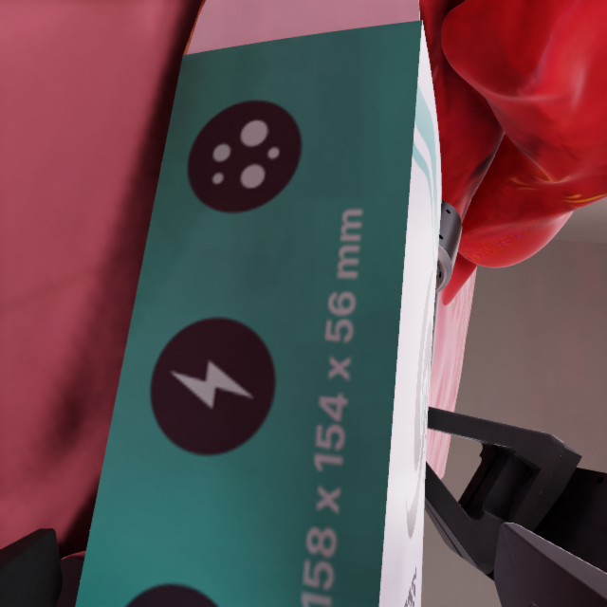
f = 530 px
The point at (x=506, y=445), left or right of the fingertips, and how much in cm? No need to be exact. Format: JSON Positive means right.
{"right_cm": 10}
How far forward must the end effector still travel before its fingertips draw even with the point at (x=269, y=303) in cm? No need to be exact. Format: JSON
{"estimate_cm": 1}
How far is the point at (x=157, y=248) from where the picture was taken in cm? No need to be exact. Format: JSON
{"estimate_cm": 11}
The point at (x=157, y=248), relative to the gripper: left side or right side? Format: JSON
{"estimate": "left"}
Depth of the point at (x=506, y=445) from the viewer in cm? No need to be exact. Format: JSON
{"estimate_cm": 24}
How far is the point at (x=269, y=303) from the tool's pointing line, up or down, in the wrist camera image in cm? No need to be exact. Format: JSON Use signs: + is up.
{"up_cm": 5}
